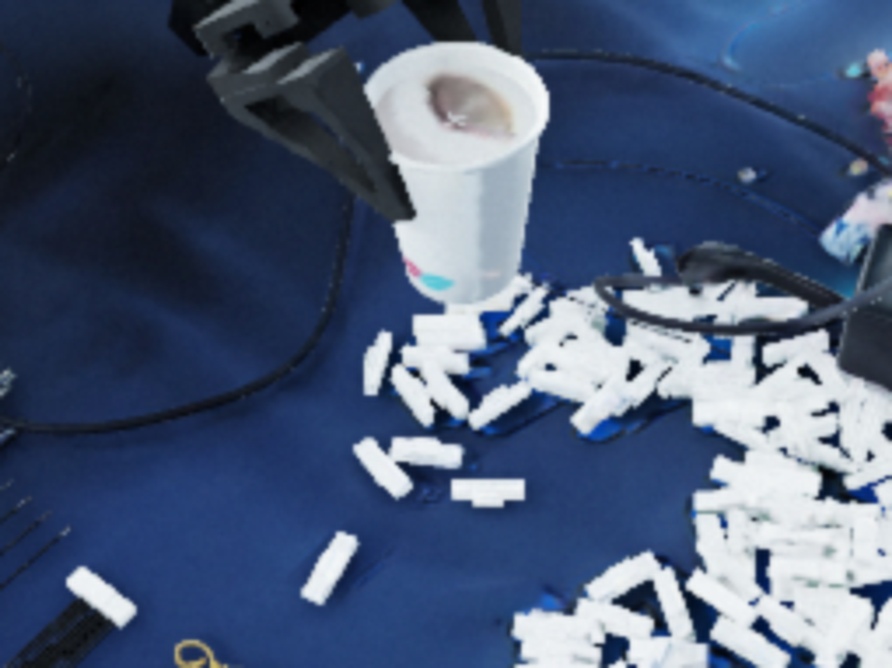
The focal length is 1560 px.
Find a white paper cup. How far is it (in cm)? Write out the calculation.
Location: (487, 117)
Opposite edges: (445, 42), (500, 289)
Size in pixels = √((500 − 445)² + (289 − 42)²) = 253 px
Actual size ≈ 10.2 cm
Depth = focal length × actual size / size in pixels = 1560 × 10.2 / 253 = 62.9 cm
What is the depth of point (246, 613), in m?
0.600
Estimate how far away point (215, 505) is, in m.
0.634
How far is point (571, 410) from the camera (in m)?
0.666
